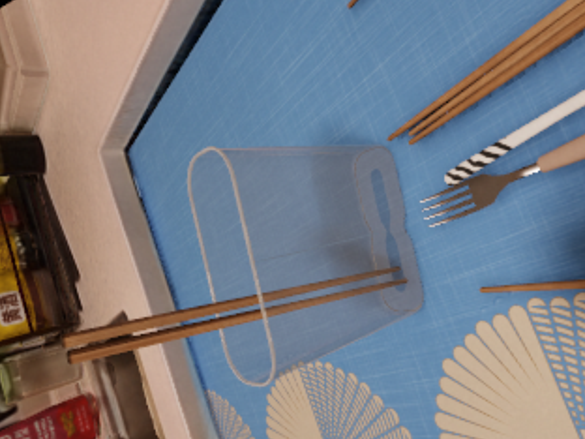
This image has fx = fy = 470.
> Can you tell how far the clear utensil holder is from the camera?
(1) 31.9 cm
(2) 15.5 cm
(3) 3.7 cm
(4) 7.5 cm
1
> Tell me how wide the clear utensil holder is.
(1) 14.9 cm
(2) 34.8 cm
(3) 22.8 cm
1
